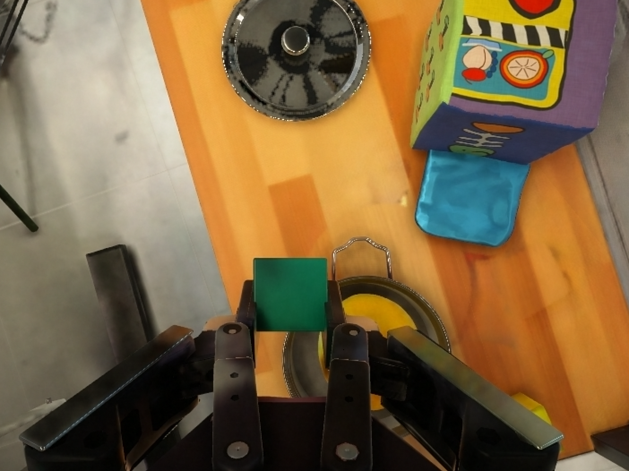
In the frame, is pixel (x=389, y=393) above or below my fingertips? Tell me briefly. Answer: Pixel (x=389, y=393) appears below the fingertips in the frame.
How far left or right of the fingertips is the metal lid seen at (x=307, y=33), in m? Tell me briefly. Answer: Estimate: 0.011 meters to the right.
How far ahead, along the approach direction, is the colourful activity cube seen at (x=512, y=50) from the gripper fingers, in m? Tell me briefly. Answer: 0.061 meters forward.
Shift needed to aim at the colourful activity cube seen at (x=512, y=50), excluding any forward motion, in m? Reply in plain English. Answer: 0.107 meters to the right and 0.104 meters up in the gripper frame.
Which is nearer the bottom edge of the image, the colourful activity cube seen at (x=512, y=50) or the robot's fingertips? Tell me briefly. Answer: The robot's fingertips are closer to the bottom edge than the colourful activity cube seen at (x=512, y=50).
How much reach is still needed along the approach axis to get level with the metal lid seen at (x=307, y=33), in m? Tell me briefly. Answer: About 0.144 meters along the axis.
